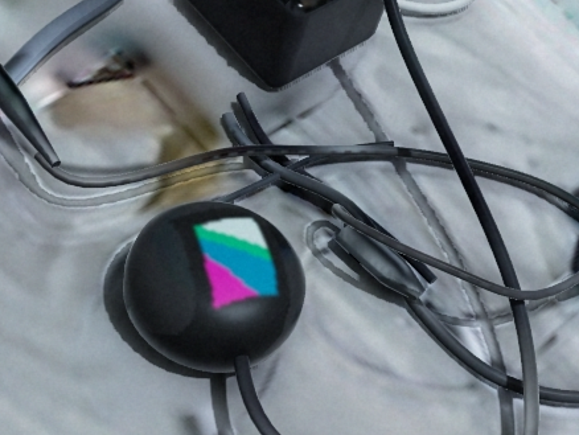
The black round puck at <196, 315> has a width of 5.4 cm.
